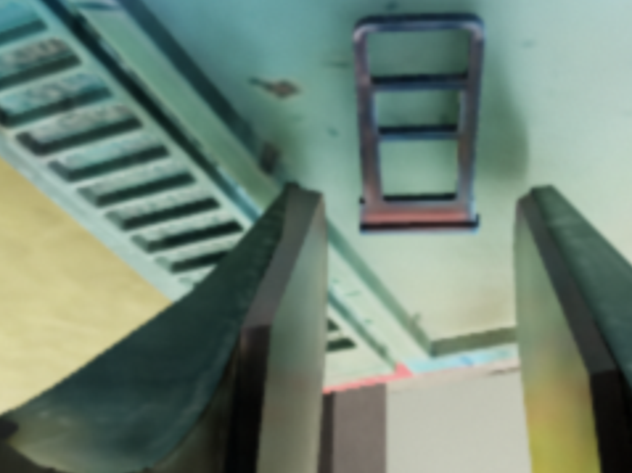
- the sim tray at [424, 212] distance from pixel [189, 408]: 8.0cm.
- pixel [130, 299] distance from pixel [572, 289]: 10.1cm.
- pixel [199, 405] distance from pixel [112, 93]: 6.4cm.
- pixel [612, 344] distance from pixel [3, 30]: 7.8cm.
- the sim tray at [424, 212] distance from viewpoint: 15.9cm.
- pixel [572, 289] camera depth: 10.6cm.
